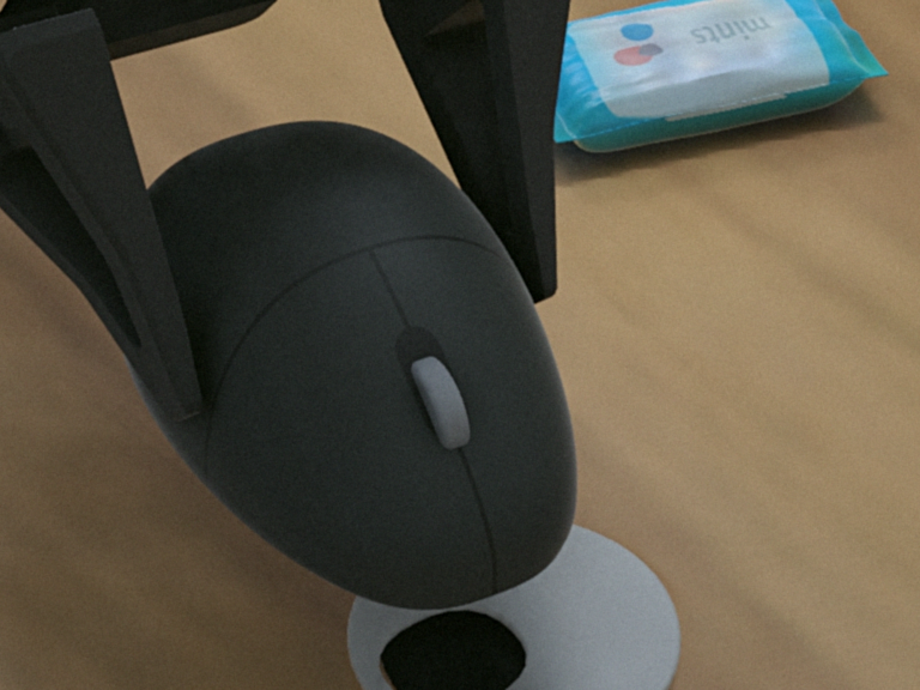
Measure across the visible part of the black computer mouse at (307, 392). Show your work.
Physical span ≈ 7.3 cm
Edges: (181, 456), (524, 284)
Apparent span = √((524 - 181)² + (456 - 284)²) = 384 px
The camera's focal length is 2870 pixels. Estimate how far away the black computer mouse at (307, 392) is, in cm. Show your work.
Depth = focal length · physical span / apparent span = 2870 · 7.3 / 384 = 54.6 cm
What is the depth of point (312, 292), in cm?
52.9
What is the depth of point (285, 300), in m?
0.529
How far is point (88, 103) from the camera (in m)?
0.510
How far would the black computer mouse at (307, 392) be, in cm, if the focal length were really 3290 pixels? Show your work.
Depth = focal length · physical span / apparent span = 3290 · 7.3 / 384 = 62.5 cm
